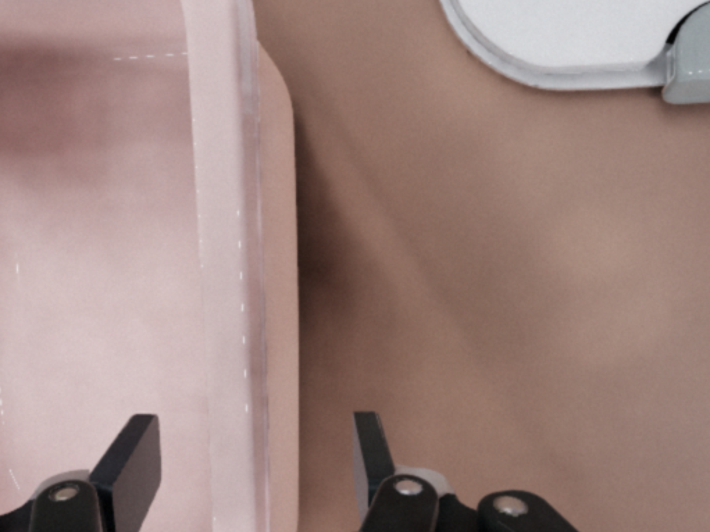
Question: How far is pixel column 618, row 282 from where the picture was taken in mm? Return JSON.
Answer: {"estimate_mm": 256}

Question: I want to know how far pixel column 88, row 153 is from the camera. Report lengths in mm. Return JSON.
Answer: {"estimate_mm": 278}

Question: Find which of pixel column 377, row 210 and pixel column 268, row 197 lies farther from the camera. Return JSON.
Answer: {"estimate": "pixel column 377, row 210"}

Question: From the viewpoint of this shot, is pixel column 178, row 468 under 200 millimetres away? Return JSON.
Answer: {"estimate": false}

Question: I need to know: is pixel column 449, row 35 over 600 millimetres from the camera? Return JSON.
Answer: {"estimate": false}

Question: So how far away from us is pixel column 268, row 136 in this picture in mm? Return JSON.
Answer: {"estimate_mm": 194}

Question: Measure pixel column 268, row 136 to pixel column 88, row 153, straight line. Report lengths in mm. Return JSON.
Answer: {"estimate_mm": 139}

